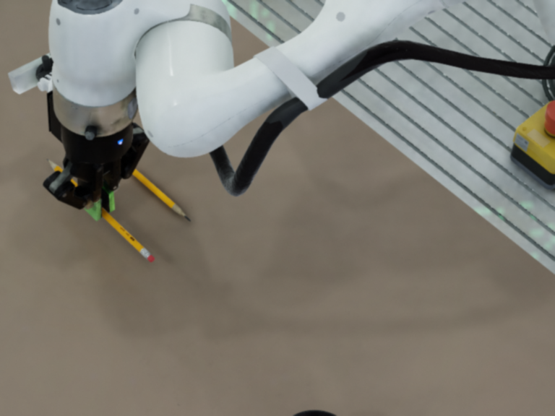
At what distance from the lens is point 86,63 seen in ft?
5.296

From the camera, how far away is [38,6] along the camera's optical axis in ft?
6.883

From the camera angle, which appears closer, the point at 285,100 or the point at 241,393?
the point at 285,100

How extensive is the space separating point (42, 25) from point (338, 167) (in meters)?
0.416

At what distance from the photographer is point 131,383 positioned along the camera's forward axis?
1.785 m

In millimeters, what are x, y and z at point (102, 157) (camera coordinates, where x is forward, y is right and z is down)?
(1744, -182, -53)

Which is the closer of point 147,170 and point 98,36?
point 98,36

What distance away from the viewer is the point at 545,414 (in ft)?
5.894

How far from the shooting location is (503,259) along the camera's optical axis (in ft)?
6.278

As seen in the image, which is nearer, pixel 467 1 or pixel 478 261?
pixel 478 261

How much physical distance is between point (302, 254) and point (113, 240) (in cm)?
21.4

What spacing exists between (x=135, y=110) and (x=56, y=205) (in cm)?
25.3

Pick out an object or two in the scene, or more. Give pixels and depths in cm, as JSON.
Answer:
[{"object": "yellow pencil", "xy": [138, 245], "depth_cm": 184.6}]

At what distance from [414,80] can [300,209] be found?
0.383 metres

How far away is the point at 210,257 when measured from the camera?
6.197 feet

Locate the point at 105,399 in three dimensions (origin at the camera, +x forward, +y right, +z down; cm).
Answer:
(177.2, -18.2, 20.3)

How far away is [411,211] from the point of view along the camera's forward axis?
6.382ft

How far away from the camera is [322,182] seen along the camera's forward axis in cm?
196.2
